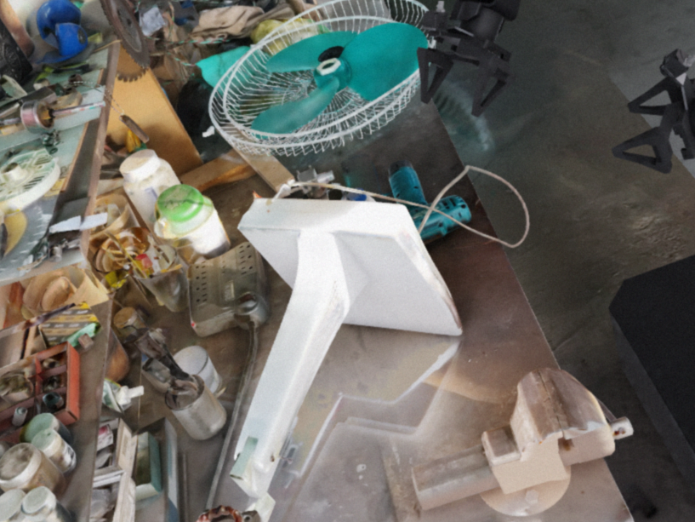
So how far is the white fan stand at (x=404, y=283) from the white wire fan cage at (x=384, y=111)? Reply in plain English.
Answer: 0.50 m
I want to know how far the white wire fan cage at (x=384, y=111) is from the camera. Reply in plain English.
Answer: Somewhere near 1.47 m.
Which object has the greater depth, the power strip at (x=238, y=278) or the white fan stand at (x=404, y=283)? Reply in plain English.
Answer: That would be the power strip.
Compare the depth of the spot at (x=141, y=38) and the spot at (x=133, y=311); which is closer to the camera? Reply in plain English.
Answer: That would be the spot at (x=133, y=311).
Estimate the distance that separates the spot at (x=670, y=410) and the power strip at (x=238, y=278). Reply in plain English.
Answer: About 0.90 m apart.
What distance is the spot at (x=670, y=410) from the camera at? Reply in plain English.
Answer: Looks like 1.67 m.
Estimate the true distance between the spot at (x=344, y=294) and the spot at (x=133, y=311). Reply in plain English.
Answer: Looks like 0.44 m.
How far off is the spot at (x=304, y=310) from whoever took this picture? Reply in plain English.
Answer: The depth is 1.00 m.
